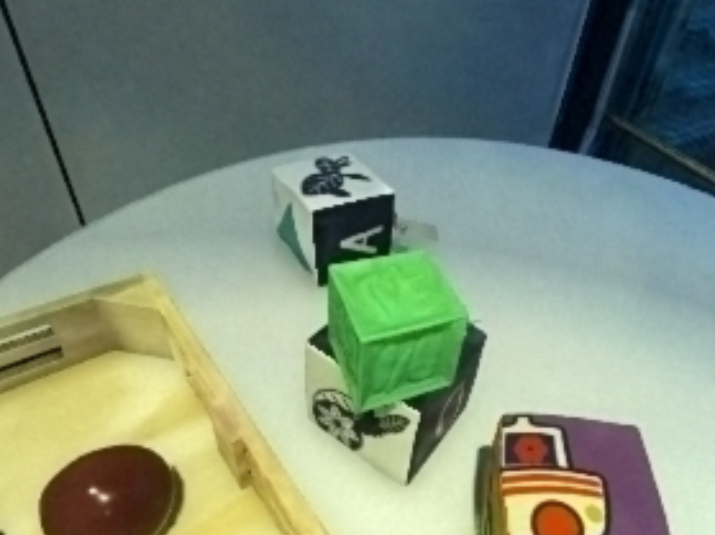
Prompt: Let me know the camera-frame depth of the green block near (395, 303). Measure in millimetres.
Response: 246 millimeters

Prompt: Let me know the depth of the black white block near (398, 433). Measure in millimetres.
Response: 278 millimeters

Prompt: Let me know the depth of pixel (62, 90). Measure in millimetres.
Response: 799 millimeters

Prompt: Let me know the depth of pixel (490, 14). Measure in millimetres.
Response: 942 millimeters

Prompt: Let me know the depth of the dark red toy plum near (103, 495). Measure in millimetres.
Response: 263 millimeters

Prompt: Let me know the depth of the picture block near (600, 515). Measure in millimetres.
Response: 206 millimeters

